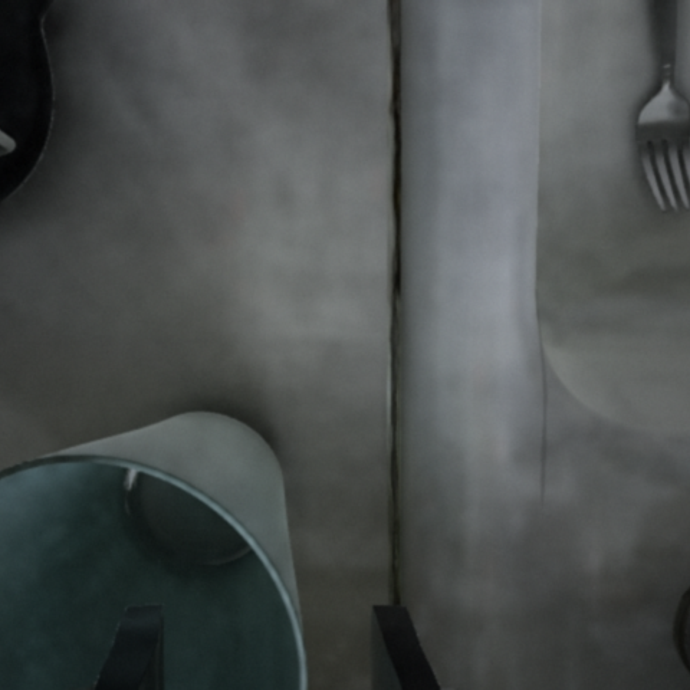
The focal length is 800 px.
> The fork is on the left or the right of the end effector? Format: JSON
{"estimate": "right"}
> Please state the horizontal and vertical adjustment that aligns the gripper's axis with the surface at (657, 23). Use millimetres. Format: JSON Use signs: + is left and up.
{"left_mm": -206, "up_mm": 191}
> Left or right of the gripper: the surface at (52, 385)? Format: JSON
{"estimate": "left"}
